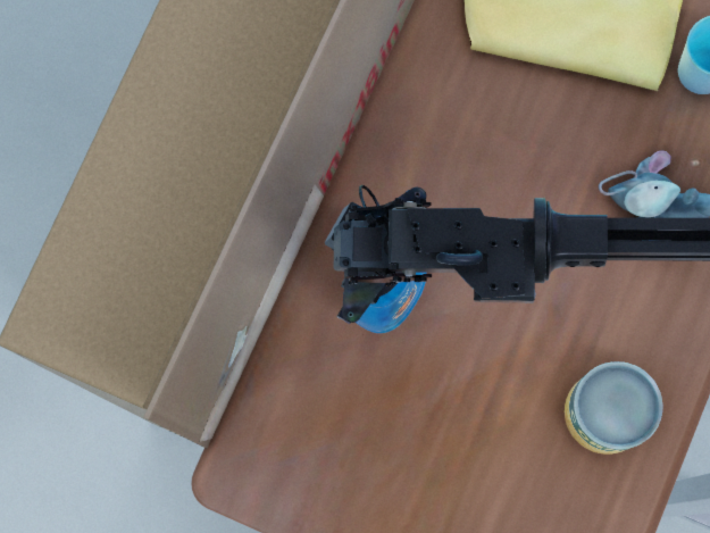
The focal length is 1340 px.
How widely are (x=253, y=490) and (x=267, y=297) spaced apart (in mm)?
153

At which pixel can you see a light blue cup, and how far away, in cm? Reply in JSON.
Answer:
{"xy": [707, 50], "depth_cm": 111.3}

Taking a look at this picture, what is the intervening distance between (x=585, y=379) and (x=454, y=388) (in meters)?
0.11

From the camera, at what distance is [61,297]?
43.80 inches

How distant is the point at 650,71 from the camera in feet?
3.62

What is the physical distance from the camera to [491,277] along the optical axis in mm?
755

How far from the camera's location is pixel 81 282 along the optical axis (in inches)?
43.88

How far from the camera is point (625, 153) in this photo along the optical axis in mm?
1102

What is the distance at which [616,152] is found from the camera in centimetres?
110.3

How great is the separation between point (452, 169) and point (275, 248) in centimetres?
17.2

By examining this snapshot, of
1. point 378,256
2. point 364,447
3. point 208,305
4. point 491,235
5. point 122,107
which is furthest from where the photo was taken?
point 122,107

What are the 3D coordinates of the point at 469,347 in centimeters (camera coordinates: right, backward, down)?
(9.2, -107.3, 6.4)

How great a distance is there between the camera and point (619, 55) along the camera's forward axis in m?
1.11

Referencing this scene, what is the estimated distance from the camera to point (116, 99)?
1.15 m

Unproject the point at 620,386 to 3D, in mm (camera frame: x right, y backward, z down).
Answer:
(200, -1014, 91)

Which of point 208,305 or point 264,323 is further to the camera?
point 264,323

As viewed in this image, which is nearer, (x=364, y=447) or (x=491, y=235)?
(x=491, y=235)

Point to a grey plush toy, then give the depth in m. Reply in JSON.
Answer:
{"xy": [662, 199], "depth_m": 1.057}

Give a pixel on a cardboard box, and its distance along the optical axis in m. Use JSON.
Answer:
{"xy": [207, 147], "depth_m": 1.136}

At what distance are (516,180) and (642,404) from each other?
0.21 meters
